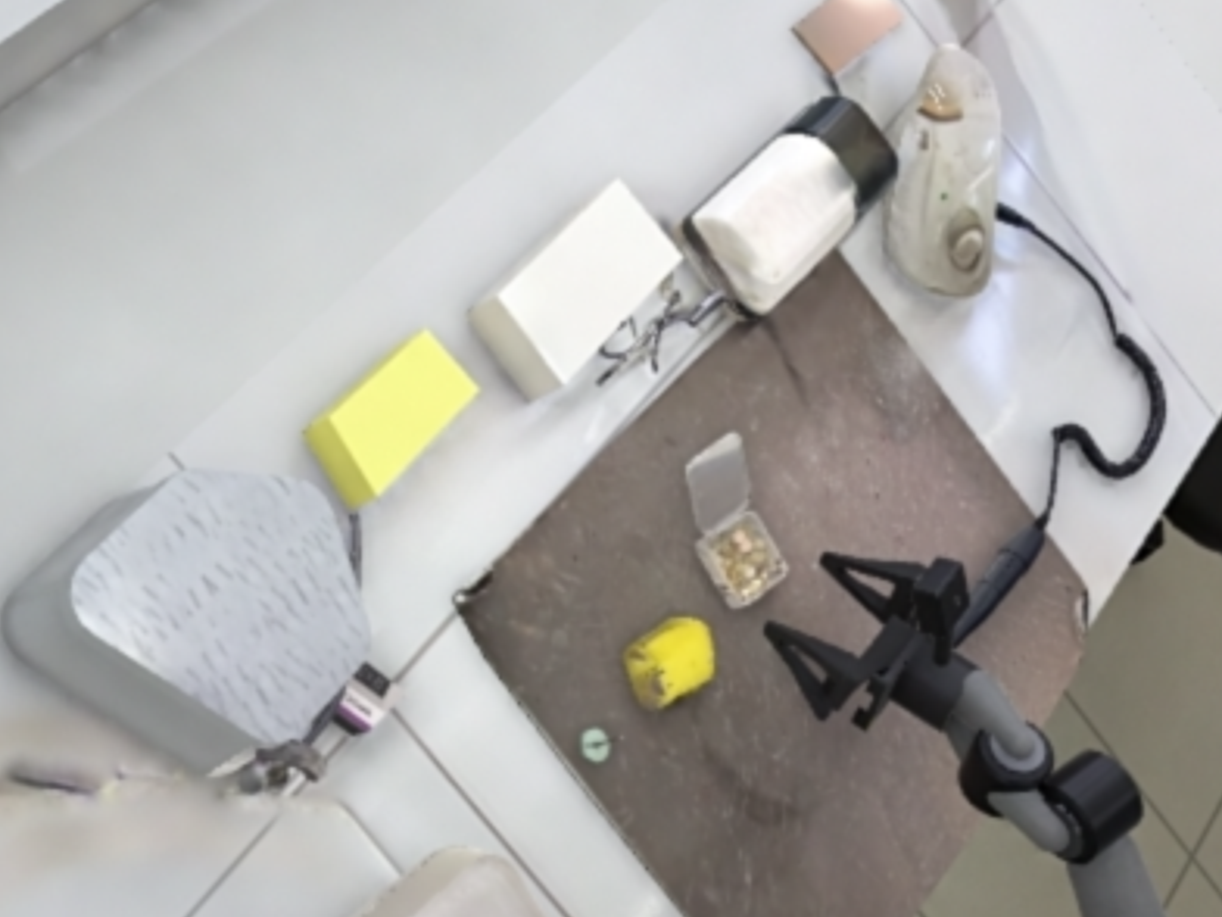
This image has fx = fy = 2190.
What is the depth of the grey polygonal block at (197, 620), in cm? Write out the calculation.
Physical span ≈ 18.8 cm
Endpoints: (104, 714), (323, 494)
Apparent span = √((323 - 104)² + (714 - 494)²) = 310 px
Distance = focal length × physical span / apparent span = 2190 × 18.8 / 310 = 132.8 cm
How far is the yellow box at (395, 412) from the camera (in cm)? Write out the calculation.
Physical span ≈ 12.2 cm
Endpoints: (327, 475), (454, 359)
Apparent span = √((454 - 327)² + (475 - 359)²) = 172 px
Distance = focal length × physical span / apparent span = 2190 × 12.2 / 172 = 155.3 cm
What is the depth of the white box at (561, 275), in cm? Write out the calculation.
Physical span ≈ 8.6 cm
Endpoints: (533, 246), (613, 330)
Apparent span = √((613 - 533)² + (330 - 246)²) = 116 px
Distance = focal length × physical span / apparent span = 2190 × 8.6 / 116 = 162.4 cm
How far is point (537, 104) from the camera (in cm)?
170.0
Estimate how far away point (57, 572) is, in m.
1.306
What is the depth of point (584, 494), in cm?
161.0
